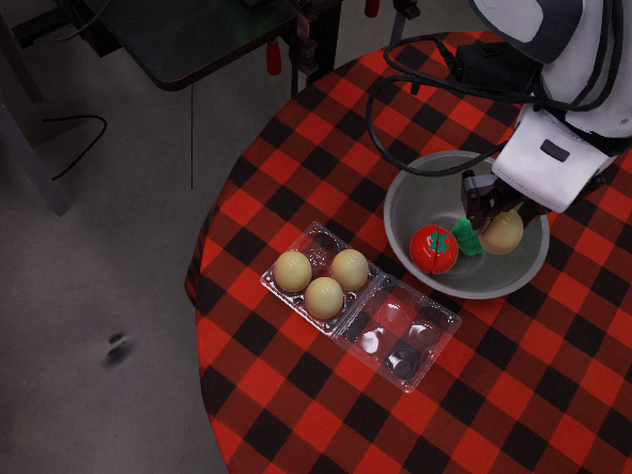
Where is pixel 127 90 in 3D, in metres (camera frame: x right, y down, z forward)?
(-0.560, -0.436, 1.781)

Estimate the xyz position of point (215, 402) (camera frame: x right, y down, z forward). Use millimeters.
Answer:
(-112, 185, 670)

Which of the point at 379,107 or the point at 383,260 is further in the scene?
the point at 379,107

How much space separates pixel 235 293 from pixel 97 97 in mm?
1263

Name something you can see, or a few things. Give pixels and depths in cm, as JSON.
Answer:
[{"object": "egg", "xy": [344, 263], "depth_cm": 68.3}, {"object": "red tomato toy", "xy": [445, 255], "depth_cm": 72.0}]

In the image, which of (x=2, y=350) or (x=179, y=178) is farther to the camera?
(x=179, y=178)

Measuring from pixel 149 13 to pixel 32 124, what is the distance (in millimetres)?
1092

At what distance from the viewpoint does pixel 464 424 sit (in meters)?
0.68

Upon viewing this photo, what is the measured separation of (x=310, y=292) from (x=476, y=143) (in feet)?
1.15

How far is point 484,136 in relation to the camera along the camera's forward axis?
0.86 meters

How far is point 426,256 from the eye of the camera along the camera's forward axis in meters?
0.72

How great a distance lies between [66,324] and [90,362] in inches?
4.55

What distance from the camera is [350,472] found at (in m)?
0.65

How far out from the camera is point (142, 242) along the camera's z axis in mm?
1566

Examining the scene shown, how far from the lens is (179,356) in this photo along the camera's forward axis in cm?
143.9

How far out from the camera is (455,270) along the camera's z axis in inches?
29.86

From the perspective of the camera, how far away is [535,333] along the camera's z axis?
730mm

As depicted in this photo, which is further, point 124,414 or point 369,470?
point 124,414
